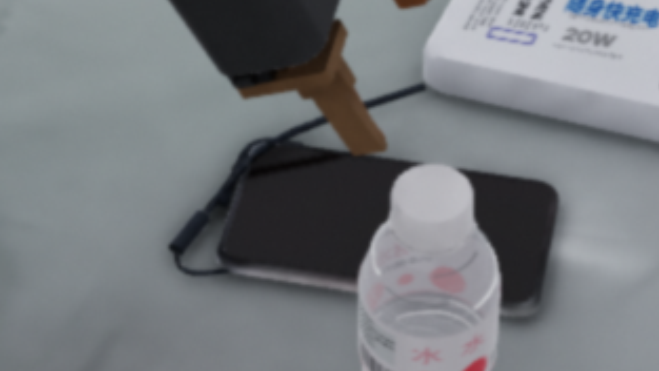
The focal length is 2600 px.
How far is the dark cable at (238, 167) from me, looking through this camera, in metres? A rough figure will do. 1.3m.
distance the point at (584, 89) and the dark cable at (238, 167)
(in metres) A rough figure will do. About 0.2m apart.
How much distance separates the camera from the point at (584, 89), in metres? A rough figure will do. Approximately 1.3m.
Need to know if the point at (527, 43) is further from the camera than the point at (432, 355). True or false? true
